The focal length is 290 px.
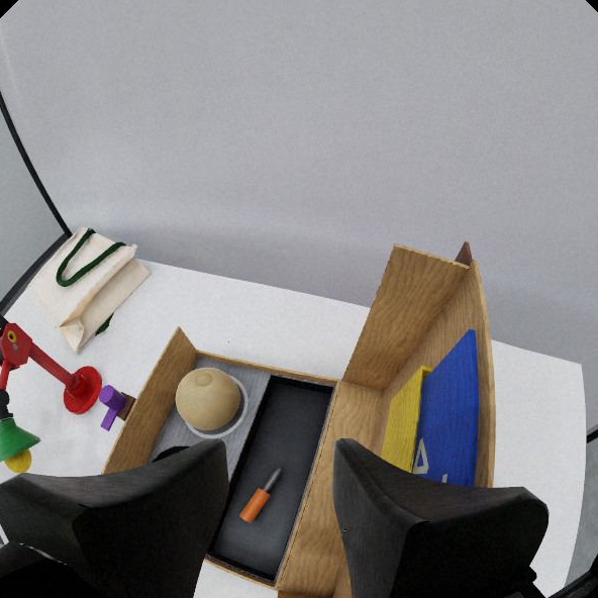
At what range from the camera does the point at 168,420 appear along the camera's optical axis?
0.960 feet

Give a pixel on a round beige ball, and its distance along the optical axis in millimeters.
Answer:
(196,401), 254 millimeters

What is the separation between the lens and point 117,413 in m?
0.236

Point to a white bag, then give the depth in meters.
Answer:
(81, 304), 0.431 meters

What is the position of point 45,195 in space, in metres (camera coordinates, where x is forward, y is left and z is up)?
(0.893, 1.118, 0.477)

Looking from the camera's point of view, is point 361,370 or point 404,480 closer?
point 404,480

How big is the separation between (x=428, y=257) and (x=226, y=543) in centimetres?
30.5

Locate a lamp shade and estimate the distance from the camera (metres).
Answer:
(1, 451), 0.152 metres

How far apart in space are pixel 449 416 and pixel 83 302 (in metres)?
0.569

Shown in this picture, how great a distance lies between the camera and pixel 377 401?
0.271 meters

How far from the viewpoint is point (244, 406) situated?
29.5 cm

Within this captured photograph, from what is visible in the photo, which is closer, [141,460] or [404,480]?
[404,480]

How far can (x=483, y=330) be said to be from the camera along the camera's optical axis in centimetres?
11.2

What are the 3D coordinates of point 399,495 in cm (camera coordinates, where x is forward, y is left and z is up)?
(4.0, -1.7, -3.4)

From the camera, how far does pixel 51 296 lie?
464 millimetres

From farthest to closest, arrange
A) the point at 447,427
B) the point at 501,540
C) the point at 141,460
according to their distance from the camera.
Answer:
the point at 141,460, the point at 447,427, the point at 501,540

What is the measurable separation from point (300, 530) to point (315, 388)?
15.4cm

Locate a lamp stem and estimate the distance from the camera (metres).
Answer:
[11,337], 0.243 metres

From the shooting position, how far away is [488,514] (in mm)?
22

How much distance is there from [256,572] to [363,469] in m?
0.245

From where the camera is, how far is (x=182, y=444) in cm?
27.1
